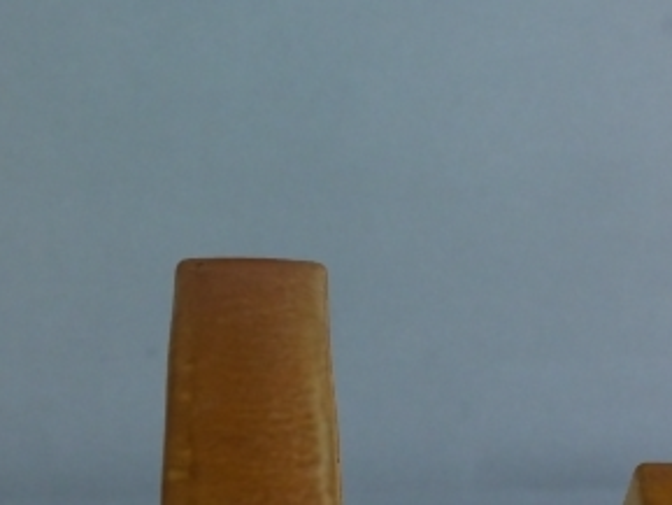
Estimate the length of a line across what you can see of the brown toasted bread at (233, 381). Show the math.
Physical size ≈ 1.8 cm
Endpoints: (165, 381), (334, 381)
Apparent size = 334 - 165 = 169 px
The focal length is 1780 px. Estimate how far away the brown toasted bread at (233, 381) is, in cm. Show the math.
Distance from the camera = focal length * physical size / apparent size = 1780 * 1.8 / 169 = 19.0 cm
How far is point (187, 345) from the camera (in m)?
0.20
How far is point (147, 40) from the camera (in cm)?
47.8
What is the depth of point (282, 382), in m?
0.19
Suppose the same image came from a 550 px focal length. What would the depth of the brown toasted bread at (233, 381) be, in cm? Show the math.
Distance from the camera = focal length * physical size / apparent size = 550 * 1.8 / 169 = 5.9 cm
